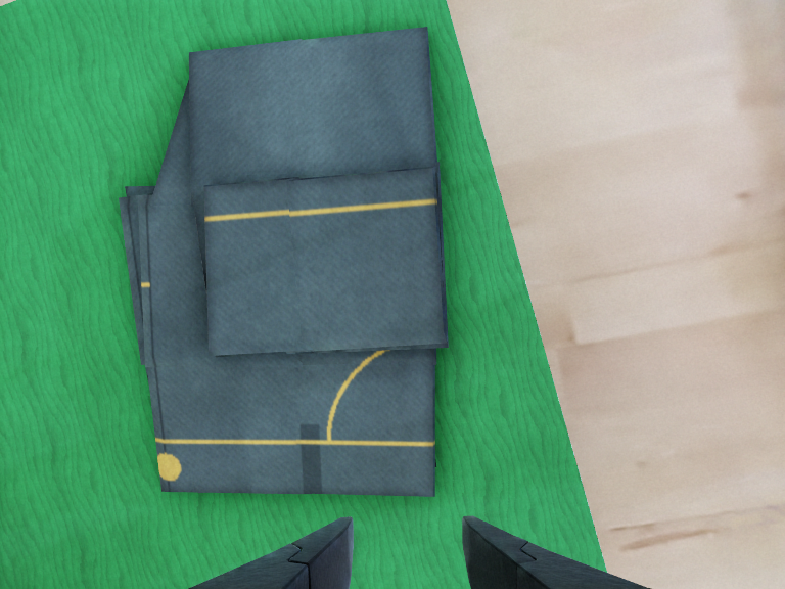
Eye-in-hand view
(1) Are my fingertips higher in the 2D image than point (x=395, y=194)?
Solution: no
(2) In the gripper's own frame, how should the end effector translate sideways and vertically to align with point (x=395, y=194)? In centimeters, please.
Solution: left by 0.4 centimeters and up by 12.2 centimeters
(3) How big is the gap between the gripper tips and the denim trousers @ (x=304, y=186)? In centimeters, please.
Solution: 14.8 centimeters
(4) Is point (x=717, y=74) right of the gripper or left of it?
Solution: right
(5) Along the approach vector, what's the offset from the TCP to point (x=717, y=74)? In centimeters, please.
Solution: 16.8 centimeters
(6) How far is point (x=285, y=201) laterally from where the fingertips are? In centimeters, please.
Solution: left by 5.6 centimeters
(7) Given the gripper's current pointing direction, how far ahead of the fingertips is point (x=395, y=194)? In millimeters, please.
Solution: 60 millimeters
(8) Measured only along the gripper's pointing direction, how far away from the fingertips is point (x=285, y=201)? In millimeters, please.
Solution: 63 millimeters
